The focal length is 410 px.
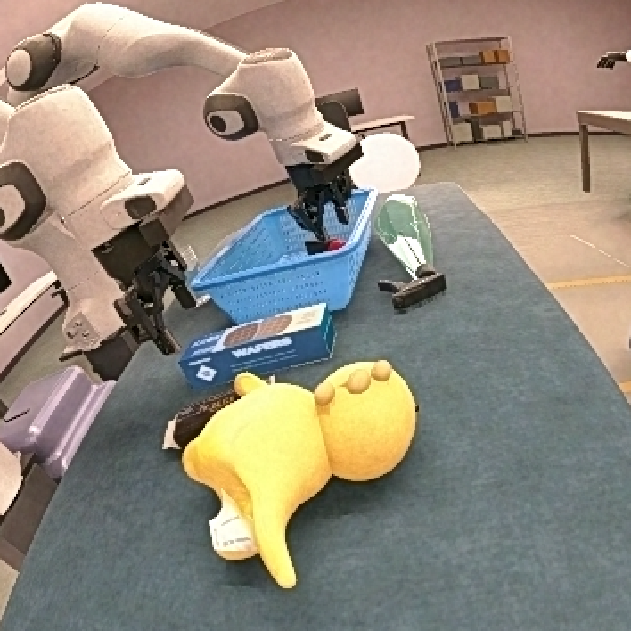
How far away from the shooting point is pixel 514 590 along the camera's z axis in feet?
0.654

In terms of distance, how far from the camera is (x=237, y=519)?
0.876 ft

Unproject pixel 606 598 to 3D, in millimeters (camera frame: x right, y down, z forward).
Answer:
(190, 171, 167)

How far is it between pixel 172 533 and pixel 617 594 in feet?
1.249

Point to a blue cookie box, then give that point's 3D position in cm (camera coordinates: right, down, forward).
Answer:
(314, 339), at (-0.1, 2.9, 48.7)

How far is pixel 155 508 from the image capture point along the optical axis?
36.7 cm

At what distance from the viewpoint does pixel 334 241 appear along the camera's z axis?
0.761m

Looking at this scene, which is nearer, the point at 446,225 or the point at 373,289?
the point at 373,289

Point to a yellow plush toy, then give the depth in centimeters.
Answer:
(259, 434), 27.5 centimeters

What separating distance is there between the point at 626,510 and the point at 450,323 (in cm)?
30.8

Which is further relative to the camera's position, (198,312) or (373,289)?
(198,312)

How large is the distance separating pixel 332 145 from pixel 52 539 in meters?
0.632

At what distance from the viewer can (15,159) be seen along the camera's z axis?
0.318 m

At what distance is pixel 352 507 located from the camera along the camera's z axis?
304 mm

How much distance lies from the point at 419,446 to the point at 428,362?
121mm

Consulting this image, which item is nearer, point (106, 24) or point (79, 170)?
point (79, 170)

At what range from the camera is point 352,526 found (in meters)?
0.287

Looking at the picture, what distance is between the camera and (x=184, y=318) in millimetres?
780

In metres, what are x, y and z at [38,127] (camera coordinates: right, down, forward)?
(-0.256, -0.193, 0.301)
